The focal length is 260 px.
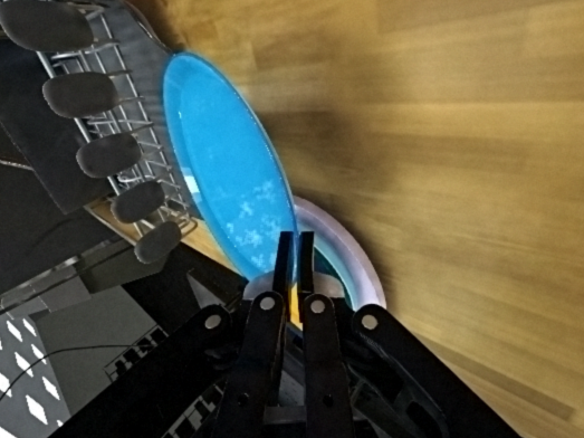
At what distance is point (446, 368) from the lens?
83mm

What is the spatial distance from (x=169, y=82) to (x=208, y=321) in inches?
6.74

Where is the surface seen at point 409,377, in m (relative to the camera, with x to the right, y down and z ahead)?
(0.035, 0.045, 0.082)

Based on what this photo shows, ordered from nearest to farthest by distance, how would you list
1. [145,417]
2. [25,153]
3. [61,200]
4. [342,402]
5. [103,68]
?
[342,402]
[145,417]
[103,68]
[25,153]
[61,200]

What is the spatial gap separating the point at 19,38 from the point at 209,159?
0.601 ft

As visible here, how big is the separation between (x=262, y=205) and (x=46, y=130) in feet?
1.795

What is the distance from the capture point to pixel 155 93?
34.5cm

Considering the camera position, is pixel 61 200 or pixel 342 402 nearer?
pixel 342 402

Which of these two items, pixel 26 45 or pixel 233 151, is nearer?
pixel 233 151

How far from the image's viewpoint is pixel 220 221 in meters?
0.260

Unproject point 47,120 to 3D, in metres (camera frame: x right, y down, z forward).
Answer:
(-0.433, -0.184, 0.482)

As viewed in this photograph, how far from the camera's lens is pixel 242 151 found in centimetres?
15.7

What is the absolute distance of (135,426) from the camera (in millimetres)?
96

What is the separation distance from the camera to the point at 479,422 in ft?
0.238

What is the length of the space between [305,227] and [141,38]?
29.8cm

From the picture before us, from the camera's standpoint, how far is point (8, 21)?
202mm

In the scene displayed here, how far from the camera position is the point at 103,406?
0.083m
